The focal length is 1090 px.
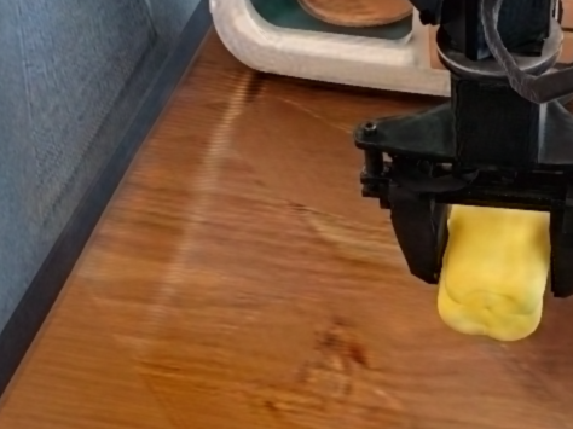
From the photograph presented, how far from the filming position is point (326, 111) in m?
0.624

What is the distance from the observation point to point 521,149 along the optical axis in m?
0.351

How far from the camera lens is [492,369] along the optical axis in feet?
1.562

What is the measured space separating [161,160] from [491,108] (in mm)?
288

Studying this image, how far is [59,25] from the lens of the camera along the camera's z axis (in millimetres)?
609

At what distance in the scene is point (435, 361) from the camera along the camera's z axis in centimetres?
48.1

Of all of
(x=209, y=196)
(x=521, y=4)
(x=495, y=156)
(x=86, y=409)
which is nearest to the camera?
(x=521, y=4)

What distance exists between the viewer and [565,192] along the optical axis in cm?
36.9

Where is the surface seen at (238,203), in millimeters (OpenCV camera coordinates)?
(-25, -6, 569)

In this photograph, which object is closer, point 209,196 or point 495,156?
point 495,156

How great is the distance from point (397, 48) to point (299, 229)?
127mm

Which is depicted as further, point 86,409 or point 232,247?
point 232,247

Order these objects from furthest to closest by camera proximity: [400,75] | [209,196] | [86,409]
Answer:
[400,75] → [209,196] → [86,409]

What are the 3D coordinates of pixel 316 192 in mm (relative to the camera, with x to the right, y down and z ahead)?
(16, -11, 572)

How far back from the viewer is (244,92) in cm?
64.2

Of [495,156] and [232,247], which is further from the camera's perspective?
[232,247]

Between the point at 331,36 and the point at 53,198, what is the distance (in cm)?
17.9

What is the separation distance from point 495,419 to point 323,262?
0.123m

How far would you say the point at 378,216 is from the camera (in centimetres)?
55.5

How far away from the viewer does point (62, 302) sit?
52.3cm

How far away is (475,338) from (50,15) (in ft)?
0.956

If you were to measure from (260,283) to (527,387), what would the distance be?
5.43 inches

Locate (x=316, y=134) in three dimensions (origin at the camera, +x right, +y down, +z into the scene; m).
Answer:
(0.017, -0.044, 0.609)
